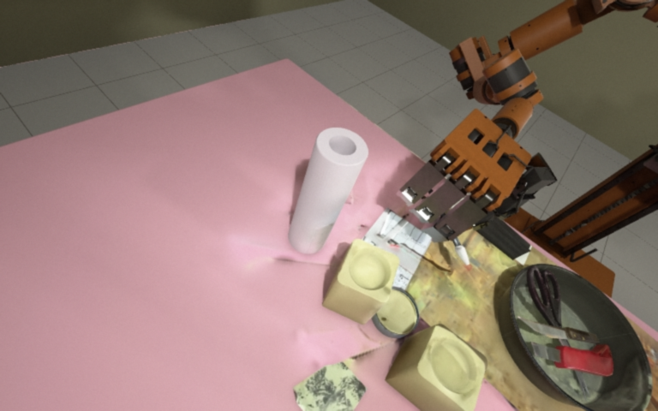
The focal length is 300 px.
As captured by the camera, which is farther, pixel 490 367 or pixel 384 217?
pixel 384 217

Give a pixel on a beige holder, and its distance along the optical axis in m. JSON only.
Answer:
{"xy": [425, 368], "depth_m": 0.362}

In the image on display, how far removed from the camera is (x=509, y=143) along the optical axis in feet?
1.516

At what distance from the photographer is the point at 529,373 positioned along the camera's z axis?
46.1 cm

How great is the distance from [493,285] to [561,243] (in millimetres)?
810

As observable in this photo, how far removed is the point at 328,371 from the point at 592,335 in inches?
19.00

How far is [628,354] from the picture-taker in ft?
1.622

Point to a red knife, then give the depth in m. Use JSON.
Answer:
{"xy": [601, 354], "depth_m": 0.519}

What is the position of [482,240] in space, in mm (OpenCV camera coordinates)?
(326, 73, 627)

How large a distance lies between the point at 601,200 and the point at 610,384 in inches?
28.36

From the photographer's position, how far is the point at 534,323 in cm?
47.6

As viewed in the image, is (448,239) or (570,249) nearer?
(448,239)

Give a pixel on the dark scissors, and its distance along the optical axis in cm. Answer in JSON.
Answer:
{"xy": [549, 309], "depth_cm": 50.7}

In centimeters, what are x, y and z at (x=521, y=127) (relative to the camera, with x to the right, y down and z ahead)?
(32.4, -13.2, 49.8)

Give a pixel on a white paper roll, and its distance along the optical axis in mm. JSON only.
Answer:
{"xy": [349, 156], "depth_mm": 369}

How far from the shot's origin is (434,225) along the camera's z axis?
446 mm

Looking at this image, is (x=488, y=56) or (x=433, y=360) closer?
(x=433, y=360)

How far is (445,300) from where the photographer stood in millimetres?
525

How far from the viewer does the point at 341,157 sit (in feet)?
1.196

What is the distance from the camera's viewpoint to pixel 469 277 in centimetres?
56.5

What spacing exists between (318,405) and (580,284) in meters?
0.518
